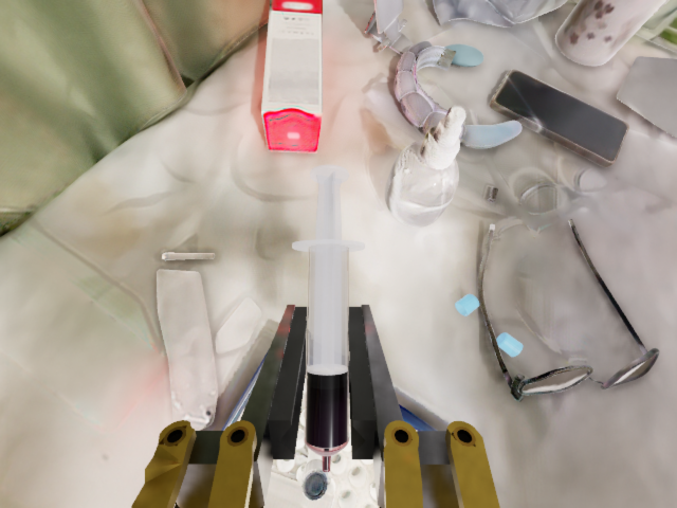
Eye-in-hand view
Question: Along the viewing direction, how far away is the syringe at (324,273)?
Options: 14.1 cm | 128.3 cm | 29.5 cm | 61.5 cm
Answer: 14.1 cm

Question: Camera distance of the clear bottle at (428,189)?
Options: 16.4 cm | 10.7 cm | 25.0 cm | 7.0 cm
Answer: 25.0 cm

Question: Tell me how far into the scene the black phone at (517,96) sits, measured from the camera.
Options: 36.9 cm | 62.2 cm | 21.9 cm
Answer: 36.9 cm

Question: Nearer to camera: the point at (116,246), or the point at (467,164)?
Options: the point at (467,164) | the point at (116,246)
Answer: the point at (116,246)

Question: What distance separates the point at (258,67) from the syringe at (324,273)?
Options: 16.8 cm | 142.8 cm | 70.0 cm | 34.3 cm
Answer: 34.3 cm

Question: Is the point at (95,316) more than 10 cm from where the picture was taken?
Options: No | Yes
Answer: Yes

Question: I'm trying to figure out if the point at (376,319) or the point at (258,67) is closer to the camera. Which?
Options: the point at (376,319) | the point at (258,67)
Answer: the point at (376,319)

